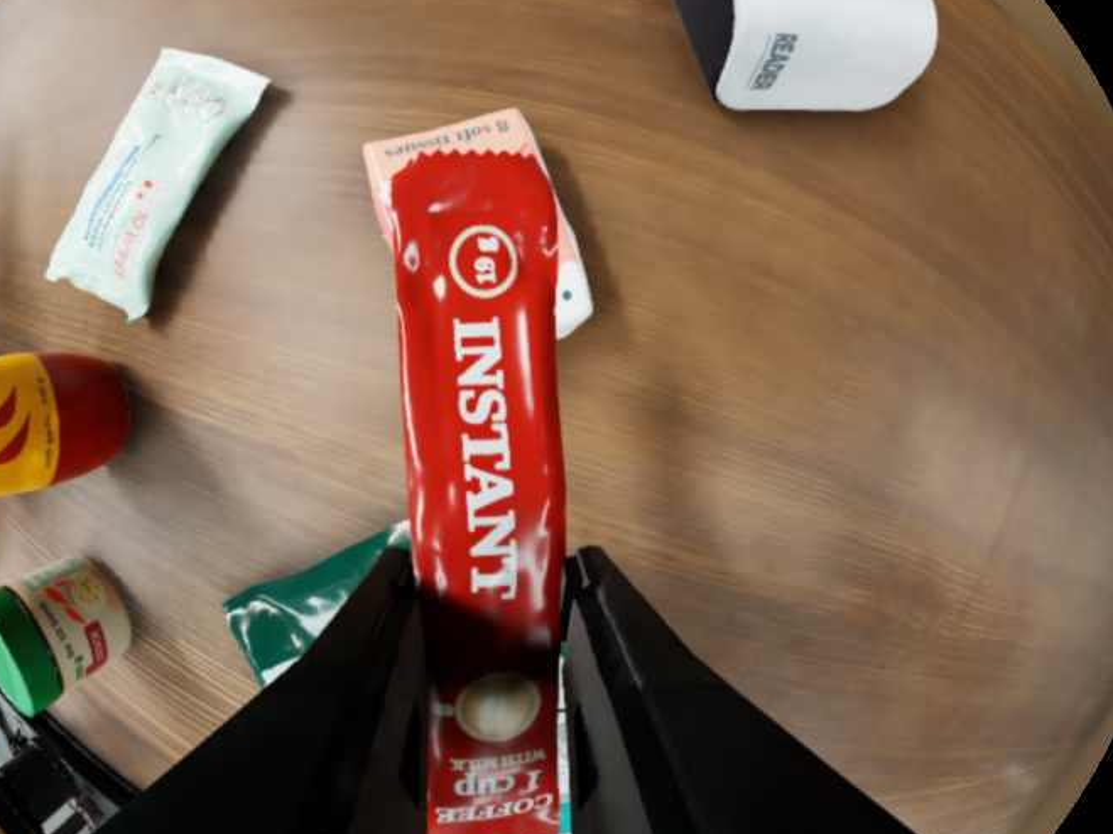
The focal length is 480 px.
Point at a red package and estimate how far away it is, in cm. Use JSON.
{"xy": [468, 324], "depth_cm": 8.2}
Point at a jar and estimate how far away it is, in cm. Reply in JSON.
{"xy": [61, 590], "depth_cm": 16.5}
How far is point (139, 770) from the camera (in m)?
0.237
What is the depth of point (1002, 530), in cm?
13.8
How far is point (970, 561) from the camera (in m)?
0.142
